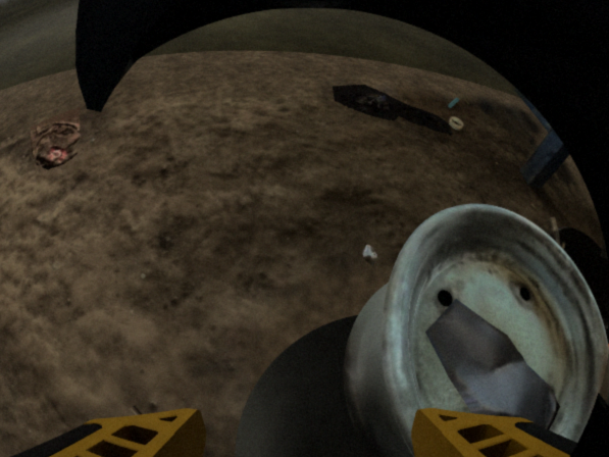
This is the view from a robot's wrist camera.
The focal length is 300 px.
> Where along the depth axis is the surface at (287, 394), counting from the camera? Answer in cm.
Depth: 18.6 centimeters.
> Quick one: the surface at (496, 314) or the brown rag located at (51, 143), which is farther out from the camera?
The brown rag located at (51, 143) is the farther one.
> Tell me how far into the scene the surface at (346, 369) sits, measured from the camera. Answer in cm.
I'd estimate 19.5 centimeters.
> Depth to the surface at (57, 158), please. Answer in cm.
Somewhere near 55.1 centimeters.
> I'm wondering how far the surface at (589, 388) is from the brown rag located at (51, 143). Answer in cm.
Straight line: 101.9 centimeters.
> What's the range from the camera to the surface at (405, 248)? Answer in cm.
Around 15.5 centimeters.
